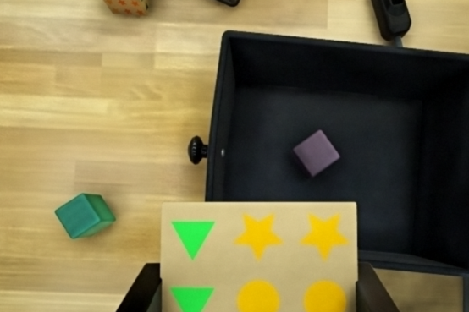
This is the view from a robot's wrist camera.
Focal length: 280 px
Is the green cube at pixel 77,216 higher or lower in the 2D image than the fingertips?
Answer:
higher
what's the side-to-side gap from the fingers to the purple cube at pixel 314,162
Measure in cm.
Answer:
4.0 centimetres right
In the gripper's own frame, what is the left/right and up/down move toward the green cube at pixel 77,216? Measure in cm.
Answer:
13.2 centimetres left / 3.1 centimetres down
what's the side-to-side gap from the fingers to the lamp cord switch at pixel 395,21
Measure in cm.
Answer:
11.0 centimetres right
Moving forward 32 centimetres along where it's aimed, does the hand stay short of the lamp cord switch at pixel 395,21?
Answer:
no
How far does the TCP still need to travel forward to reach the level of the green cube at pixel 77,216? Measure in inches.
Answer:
about 4.4 inches
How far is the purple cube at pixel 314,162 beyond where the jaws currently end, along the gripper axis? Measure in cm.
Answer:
about 12.1 centimetres
